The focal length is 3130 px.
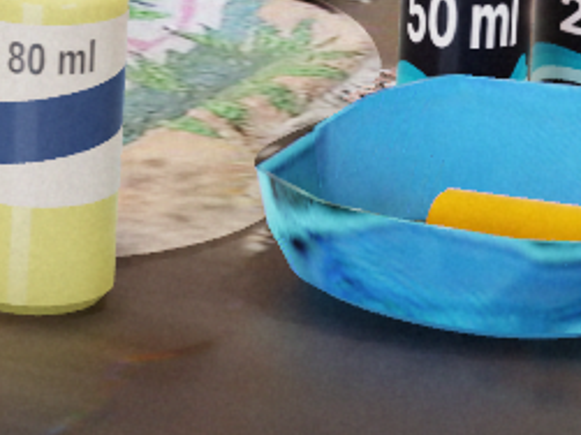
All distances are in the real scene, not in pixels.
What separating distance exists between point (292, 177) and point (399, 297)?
0.185 feet

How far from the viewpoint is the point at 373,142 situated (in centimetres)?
72.9

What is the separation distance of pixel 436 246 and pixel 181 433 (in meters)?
0.082

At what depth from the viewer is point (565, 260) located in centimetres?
65.6

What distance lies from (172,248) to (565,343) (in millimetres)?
105

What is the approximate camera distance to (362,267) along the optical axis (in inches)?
26.49

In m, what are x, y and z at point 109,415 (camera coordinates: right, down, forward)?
(-0.036, 0.039, 0.618)

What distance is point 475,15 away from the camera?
776mm

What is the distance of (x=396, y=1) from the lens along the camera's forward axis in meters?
0.982

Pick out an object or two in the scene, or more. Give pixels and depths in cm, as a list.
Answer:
- pale yellow bottle [17, 209]: 66.5 cm

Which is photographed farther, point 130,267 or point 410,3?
point 410,3

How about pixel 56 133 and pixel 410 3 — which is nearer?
pixel 56 133

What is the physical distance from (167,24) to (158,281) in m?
0.233

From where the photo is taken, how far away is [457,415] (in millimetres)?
625

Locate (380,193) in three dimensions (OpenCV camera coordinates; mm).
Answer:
(21, -6, 734)

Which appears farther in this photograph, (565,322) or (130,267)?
(130,267)

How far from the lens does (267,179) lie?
27.28 inches

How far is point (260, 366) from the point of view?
2.129 ft
